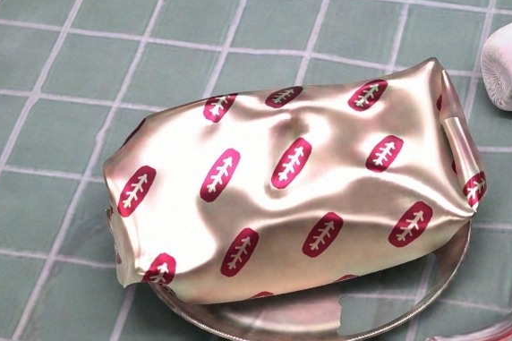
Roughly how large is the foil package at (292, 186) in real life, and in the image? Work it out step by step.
True size ≈ 14.8 cm
Edge pixels: (106, 220), (479, 153)
Size in the image = √((479 - 106)² + (220 - 153)²) = 379 px
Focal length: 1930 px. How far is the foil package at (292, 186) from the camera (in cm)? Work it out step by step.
Distance from the camera = focal length × true size / size in the image = 1930 × 14.8 / 379 = 75.4 cm
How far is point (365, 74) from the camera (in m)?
0.873
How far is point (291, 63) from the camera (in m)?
0.878
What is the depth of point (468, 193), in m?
0.749
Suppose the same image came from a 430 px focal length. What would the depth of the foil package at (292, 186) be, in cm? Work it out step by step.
Distance from the camera = focal length × true size / size in the image = 430 × 14.8 / 379 = 16.8 cm
